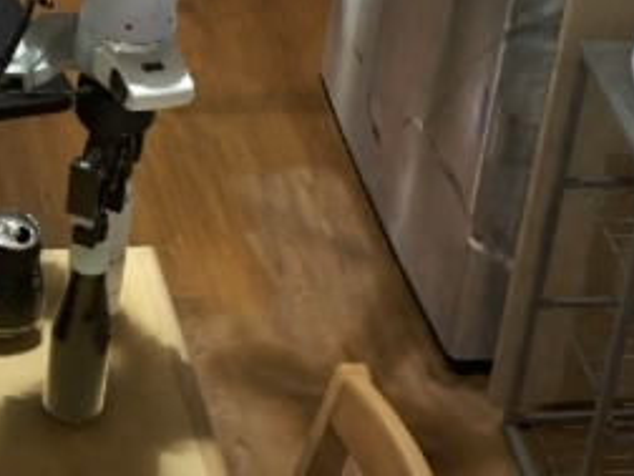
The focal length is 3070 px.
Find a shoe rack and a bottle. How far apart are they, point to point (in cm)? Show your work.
Shoe rack: at (607, 66), depth ≈ 390.3 cm
Bottle: at (79, 401), depth ≈ 293.3 cm
Gap in the image plane ≈ 67.2 cm
Depth gap = 390.3 − 293.3 = 97.0 cm
Total distance = √(gap in the image plane² + depth gap²) = √(67.2² + 97.0²) = 118.0 cm
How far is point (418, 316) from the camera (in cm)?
445.1
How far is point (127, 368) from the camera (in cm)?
302.9
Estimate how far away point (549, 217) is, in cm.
406.4
